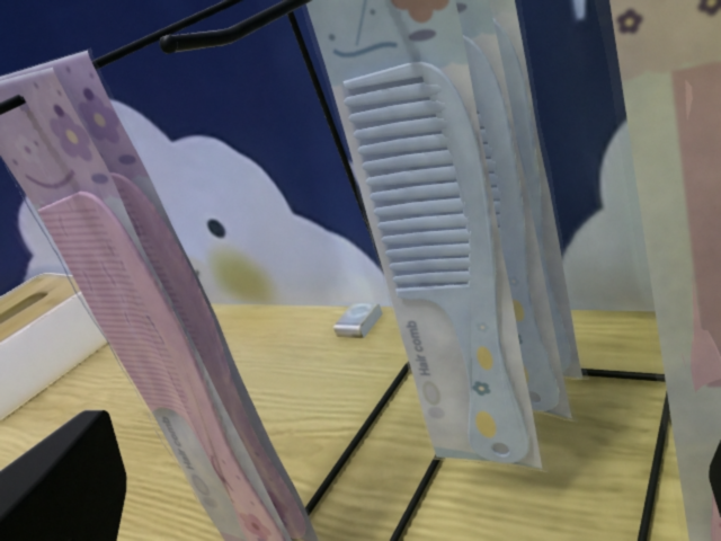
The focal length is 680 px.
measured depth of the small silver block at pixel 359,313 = 22.6 in
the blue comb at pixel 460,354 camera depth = 12.8 in
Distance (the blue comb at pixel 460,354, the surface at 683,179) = 6.4 in
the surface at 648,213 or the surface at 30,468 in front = the surface at 30,468
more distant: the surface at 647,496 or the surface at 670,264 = the surface at 647,496
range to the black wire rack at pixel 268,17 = 7.5 in
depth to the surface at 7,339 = 24.2 in
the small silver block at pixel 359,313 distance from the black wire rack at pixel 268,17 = 15.7 in
